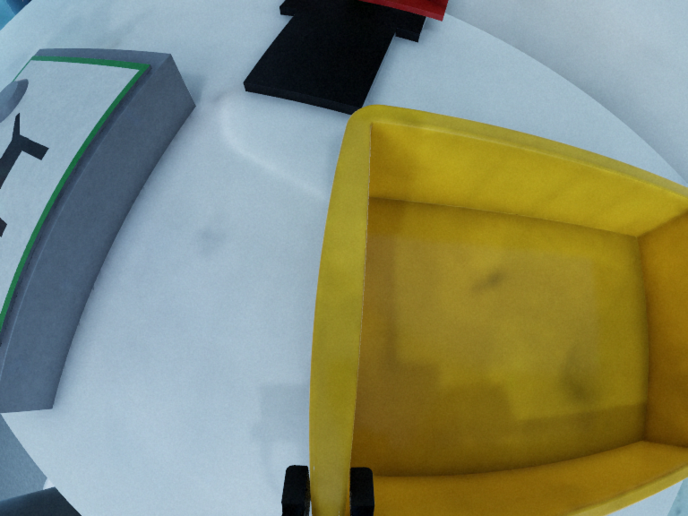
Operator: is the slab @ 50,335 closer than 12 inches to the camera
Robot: Yes.
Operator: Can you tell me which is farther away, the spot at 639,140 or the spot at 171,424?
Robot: The spot at 639,140.
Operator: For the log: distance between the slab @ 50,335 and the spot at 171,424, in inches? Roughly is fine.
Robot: 4 inches.
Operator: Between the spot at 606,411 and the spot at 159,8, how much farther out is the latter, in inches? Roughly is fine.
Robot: 4 inches.
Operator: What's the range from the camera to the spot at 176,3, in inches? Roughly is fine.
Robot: 11 inches.
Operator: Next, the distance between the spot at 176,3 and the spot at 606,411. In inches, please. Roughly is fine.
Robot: 21 inches.
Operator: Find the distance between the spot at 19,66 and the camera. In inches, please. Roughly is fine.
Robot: 10 inches.
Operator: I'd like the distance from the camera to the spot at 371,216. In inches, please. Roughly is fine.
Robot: 8 inches.
